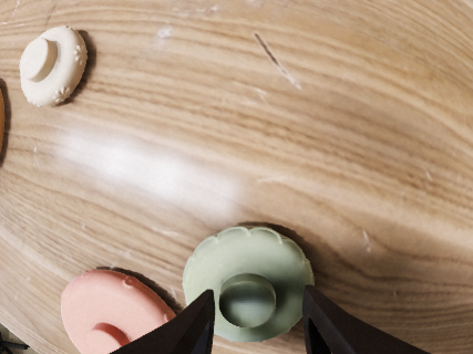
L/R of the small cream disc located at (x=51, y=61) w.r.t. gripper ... left
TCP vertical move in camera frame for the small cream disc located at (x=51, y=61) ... up
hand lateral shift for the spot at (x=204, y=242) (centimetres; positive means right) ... -2.6
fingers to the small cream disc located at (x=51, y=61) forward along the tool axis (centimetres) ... 3.1
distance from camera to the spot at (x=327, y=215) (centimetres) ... 12.9
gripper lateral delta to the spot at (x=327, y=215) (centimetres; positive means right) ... 3.5
